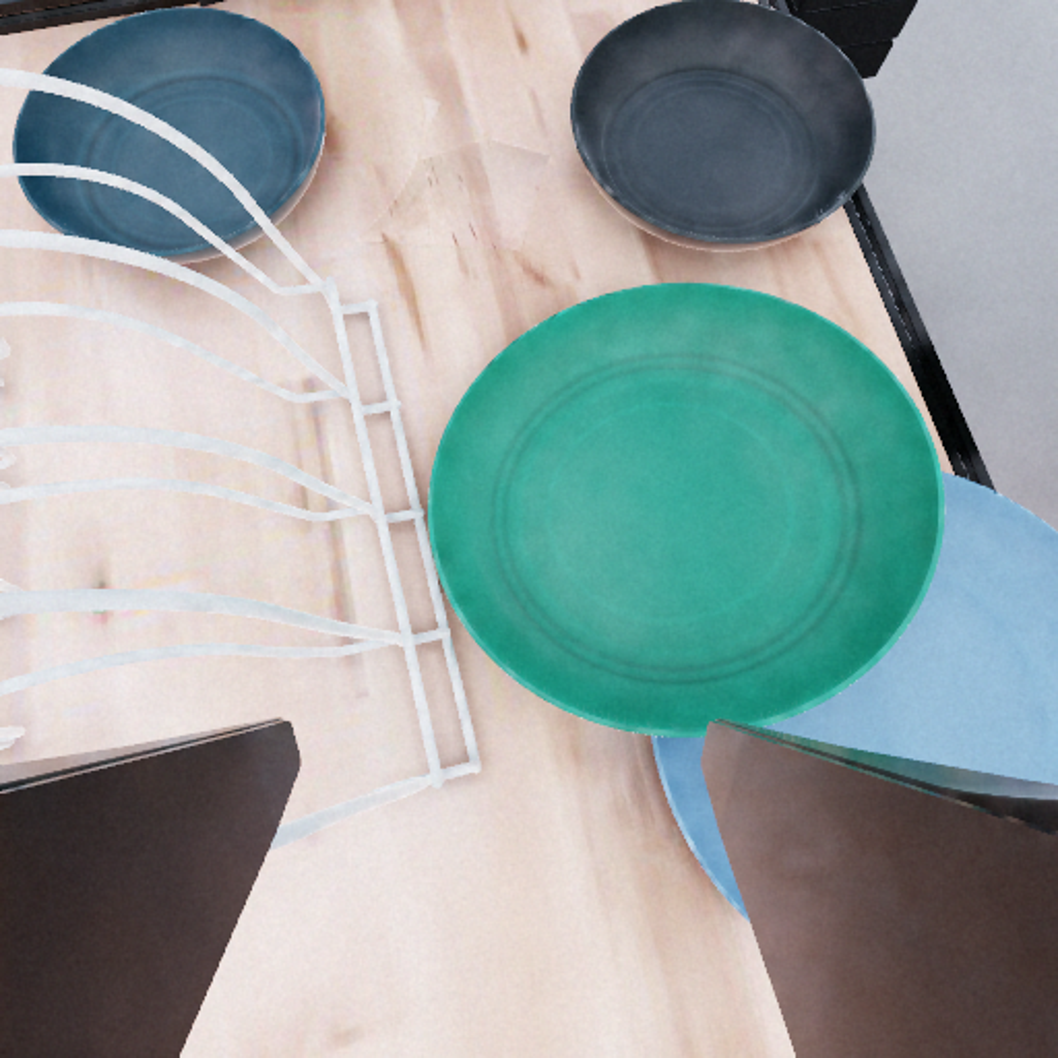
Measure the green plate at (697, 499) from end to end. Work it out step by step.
Physical size: about 25.2 cm
Opposite edges: (428, 510), (944, 510)
Size in the image = 944 - 428 = 516 px
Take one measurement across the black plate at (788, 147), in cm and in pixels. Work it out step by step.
Physical size: about 19.5 cm
Opposite edges: (570, 126), (875, 126)
Size in the image = 875 - 570 = 305 px
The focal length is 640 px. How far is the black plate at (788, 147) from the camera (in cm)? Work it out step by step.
Depth = focal length * physical size / size in the image = 640 * 19.5 / 305 = 40.9 cm
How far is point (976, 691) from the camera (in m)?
0.344
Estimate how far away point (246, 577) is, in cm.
36.3
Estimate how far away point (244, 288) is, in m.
0.411
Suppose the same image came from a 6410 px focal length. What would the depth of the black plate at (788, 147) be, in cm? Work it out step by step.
Depth = focal length * physical size / size in the image = 6410 * 19.5 / 305 = 409.8 cm
